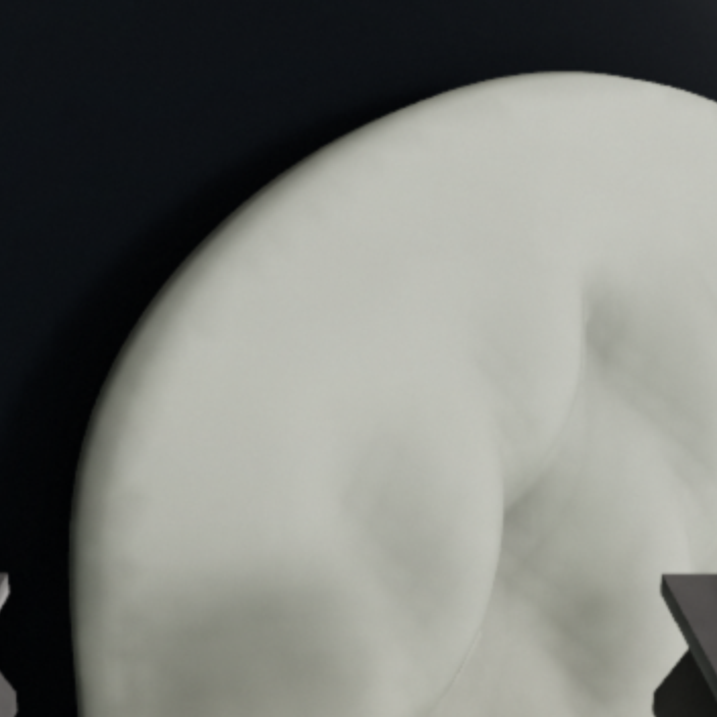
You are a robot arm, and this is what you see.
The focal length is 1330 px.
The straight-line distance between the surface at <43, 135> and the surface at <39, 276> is 2.1 centimeters.
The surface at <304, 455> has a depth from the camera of 19.5 centimeters.
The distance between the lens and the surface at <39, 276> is 19.9 centimeters.
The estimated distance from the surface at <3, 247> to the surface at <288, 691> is 7.8 centimeters.
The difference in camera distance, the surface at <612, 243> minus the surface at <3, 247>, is 3.3 centimeters.
